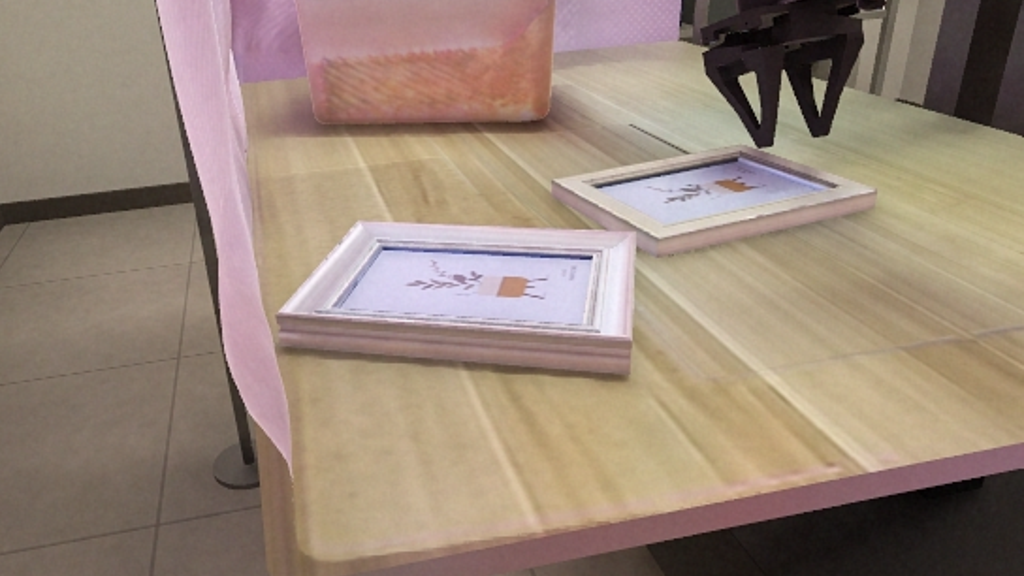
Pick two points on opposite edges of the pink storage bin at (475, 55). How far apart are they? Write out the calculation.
True span ≈ 27.1 cm
Edge pixels: (301, 37), (553, 33)
Span in pixels = √((553 - 301)² + (37 - 33)²) = 252 px
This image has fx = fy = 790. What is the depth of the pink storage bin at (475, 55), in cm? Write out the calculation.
Distance = focal length · true span / span in pixels = 790 · 27.1 / 252 = 85.0 cm
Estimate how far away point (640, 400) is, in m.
0.39
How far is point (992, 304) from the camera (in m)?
0.45
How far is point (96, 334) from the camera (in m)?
2.08
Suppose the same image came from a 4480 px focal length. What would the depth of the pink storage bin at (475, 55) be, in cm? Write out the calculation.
Distance = focal length · true span / span in pixels = 4480 · 27.1 / 252 = 481.8 cm
